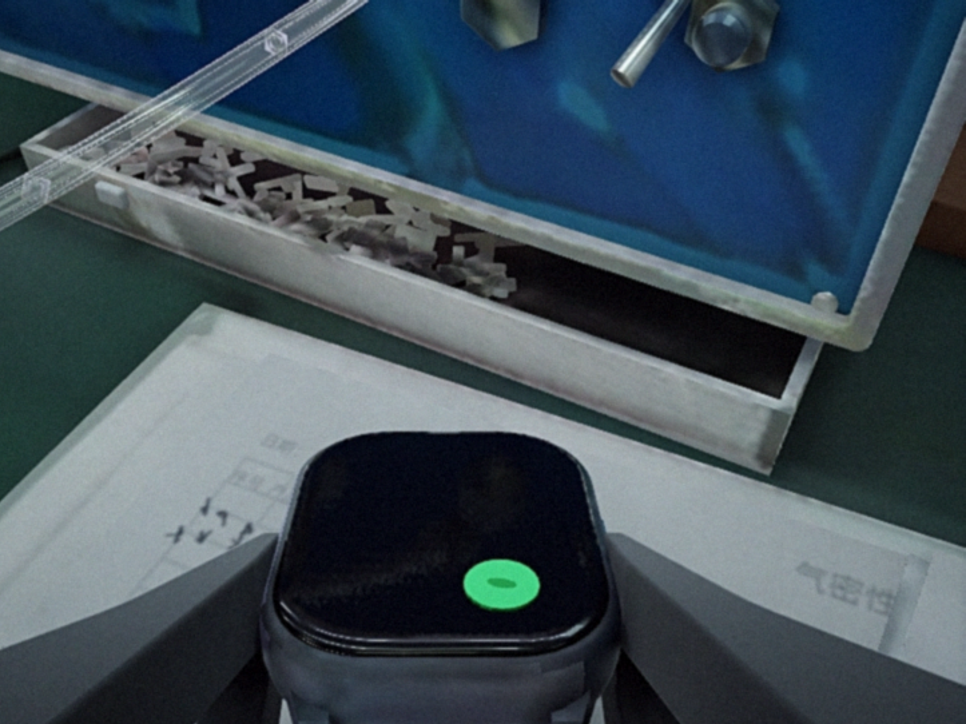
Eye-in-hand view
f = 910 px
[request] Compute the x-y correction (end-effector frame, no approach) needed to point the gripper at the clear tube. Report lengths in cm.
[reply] 3.0 centimeters left; 5.6 centimeters up
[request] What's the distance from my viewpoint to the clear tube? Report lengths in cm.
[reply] about 11.7 centimeters
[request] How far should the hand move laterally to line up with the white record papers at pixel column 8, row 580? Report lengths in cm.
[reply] 8.0 centimeters left
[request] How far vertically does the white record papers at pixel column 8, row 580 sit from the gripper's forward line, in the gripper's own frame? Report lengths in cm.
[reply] 3.3 centimeters down
